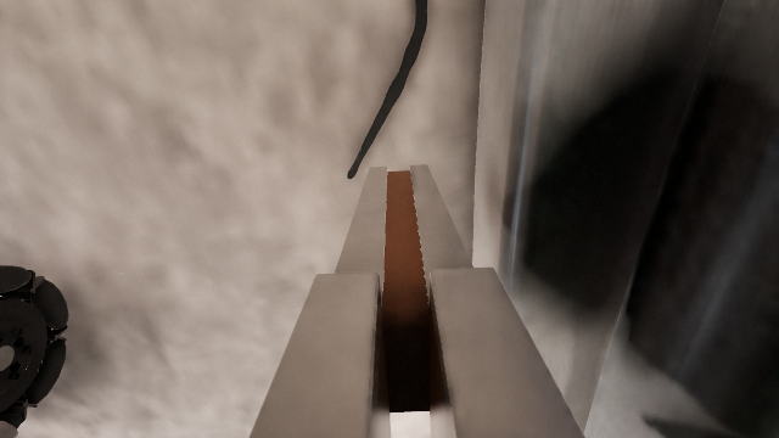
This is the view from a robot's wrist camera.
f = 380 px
1. Report the thin dark bent strip at 412,59's offset above or below the gripper's aim line in the gripper's own frame. (Unit: metres) Digits only. Positive means down.
-0.019
2. Report the spot at pixel 775,114's offset above or below the gripper's aim line in the gripper's own frame. (Unit: metres) Digits only. Count down as positive.
-0.008
3. Report the spot at pixel 705,399's offset above or below the gripper's aim line in the gripper's own frame. (Unit: metres) Digits only. Count down as positive.
0.128
4. What distance is the thin dark bent strip at 412,59 from the camera at, in metres? Digits only.
0.258
5. Could you work out how far sideways the hand must move to line up with the thin dark bent strip at 412,59, in metres? Digits only. Positive means left.
-0.012
6. Along the approach vector, what's the offset from the TCP to the spot at pixel 705,399, in metres? Digits only.
0.053
7. Is the spot at pixel 746,197 rightward of where the gripper currently is?
yes
